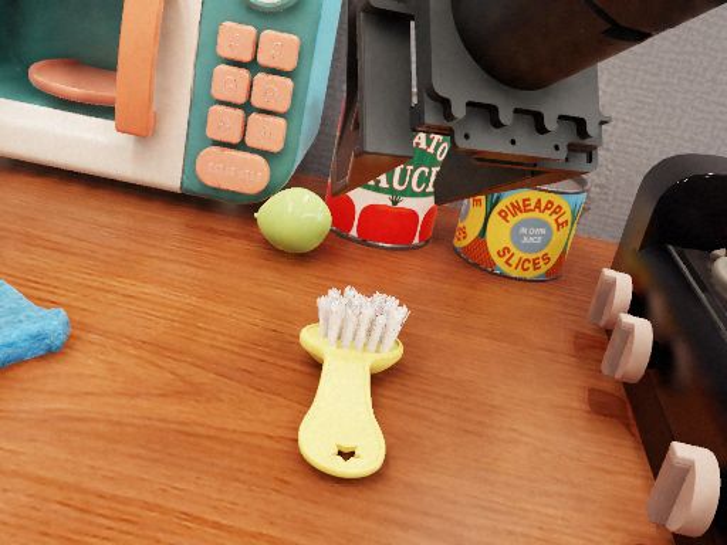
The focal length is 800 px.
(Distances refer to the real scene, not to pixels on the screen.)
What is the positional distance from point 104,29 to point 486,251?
0.281 metres

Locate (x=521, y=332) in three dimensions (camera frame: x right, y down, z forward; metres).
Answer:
(0.077, 0.029, 0.387)

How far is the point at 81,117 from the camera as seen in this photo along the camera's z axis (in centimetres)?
44.2

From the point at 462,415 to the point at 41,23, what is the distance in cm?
38.1

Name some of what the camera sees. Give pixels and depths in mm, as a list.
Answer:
- light green fruit (281,215): 403 mm
- yellow brush (345,355): 310 mm
- stove knob (675,501): 242 mm

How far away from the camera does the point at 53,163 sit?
1.454 feet

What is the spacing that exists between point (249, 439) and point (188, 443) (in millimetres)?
21

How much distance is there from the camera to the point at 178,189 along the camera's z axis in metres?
0.443

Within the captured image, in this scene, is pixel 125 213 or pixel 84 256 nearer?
pixel 84 256

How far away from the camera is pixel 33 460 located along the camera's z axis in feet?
0.794

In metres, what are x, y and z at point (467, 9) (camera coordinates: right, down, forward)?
(0.035, -0.088, 0.266)

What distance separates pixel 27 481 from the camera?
0.234 m

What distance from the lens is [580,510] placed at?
0.270 m

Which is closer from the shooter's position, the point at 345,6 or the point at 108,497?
the point at 108,497

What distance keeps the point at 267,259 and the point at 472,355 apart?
12.0 cm

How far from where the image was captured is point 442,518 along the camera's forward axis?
0.830ft

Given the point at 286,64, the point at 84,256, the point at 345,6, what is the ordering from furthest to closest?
the point at 345,6
the point at 286,64
the point at 84,256

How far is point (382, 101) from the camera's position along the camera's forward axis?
0.936ft
